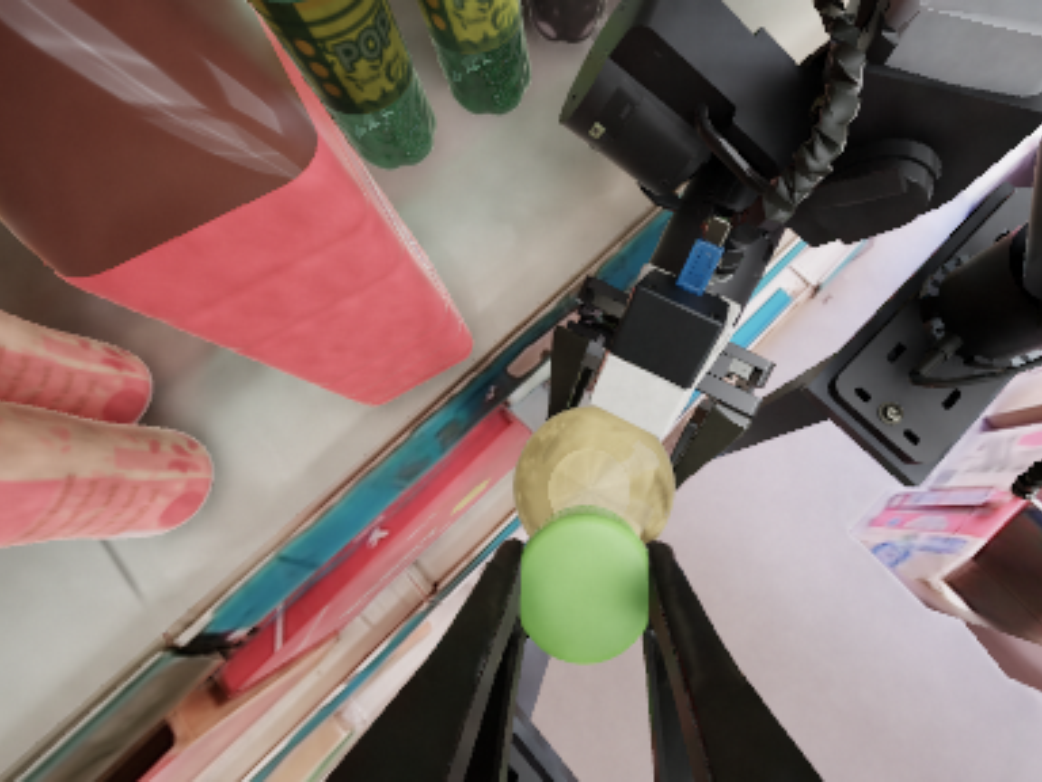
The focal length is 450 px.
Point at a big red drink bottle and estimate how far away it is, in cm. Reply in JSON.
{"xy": [318, 275], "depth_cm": 16.9}
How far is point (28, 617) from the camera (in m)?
0.275
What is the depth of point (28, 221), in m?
0.114
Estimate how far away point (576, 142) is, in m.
0.349
